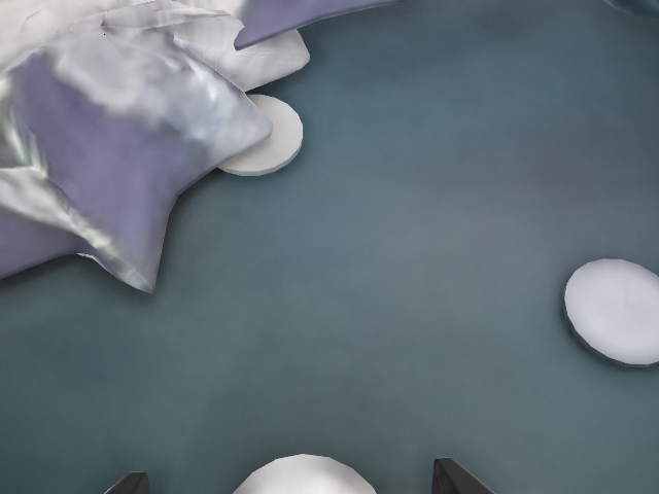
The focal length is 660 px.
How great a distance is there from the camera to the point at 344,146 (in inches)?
6.79

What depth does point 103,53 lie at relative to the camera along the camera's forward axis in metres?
0.139

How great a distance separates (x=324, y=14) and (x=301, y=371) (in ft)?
0.291

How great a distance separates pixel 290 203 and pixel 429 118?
0.155 ft

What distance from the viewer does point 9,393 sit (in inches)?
5.23

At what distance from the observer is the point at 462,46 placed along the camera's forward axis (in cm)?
19.6

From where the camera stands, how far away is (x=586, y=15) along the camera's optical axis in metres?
0.206

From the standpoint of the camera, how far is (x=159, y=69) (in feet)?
0.468

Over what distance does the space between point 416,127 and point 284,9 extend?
4.6 centimetres

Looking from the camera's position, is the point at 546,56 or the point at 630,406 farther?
the point at 546,56

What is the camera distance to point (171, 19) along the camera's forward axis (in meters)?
0.152

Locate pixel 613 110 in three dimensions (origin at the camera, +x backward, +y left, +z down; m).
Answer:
(-0.184, -0.079, -0.038)

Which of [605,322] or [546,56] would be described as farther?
[546,56]

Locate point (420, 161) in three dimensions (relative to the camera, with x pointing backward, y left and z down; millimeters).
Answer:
(-171, -24, -22)

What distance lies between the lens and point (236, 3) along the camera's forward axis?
0.160m

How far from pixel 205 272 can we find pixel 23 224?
3.9 cm
